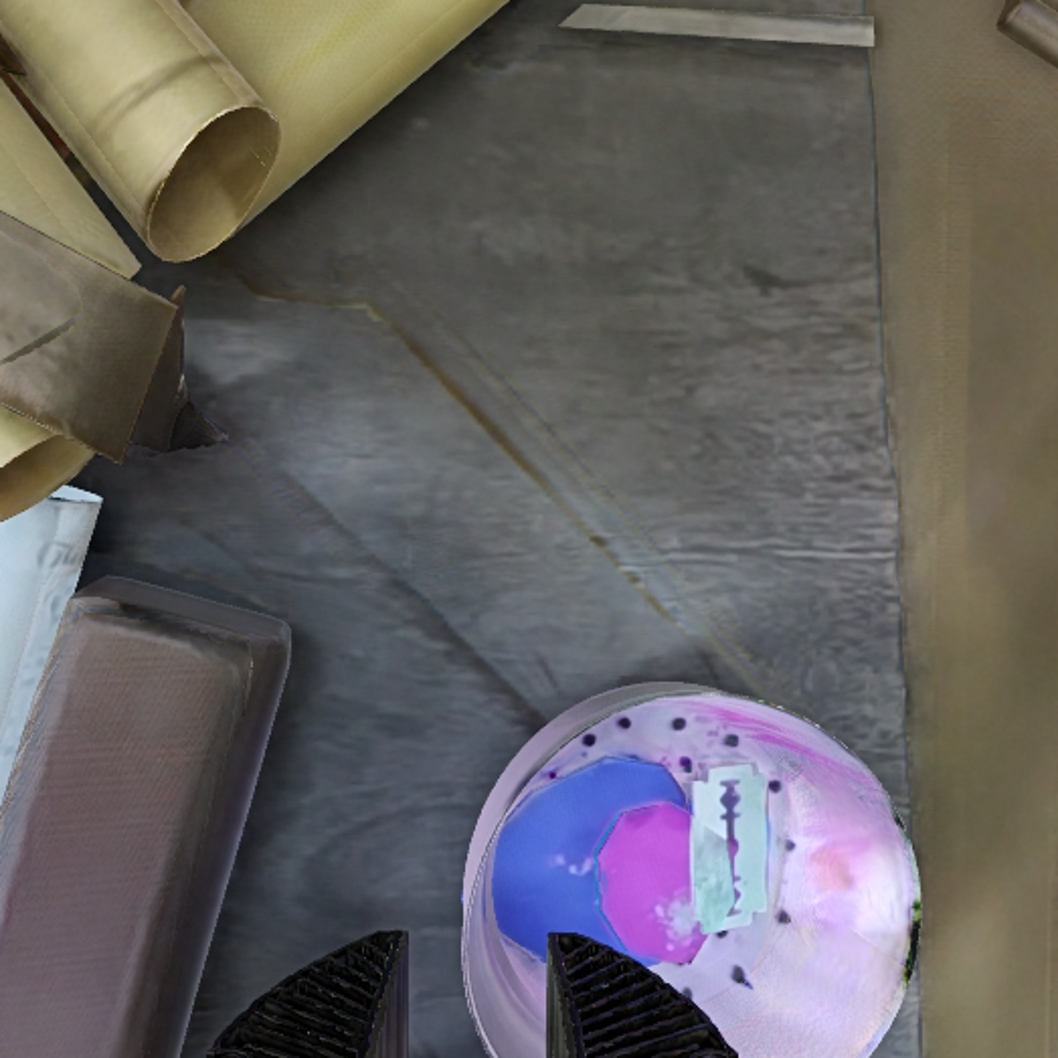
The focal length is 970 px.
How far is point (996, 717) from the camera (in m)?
0.27
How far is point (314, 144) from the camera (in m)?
0.21
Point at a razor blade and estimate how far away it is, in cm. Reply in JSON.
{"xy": [727, 798], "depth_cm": 25.0}
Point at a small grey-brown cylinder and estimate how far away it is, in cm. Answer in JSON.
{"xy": [1022, 9], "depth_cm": 25.4}
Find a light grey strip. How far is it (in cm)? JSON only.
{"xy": [779, 23], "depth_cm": 24.6}
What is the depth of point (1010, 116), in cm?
26.3
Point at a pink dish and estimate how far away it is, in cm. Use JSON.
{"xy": [789, 1008], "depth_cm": 24.2}
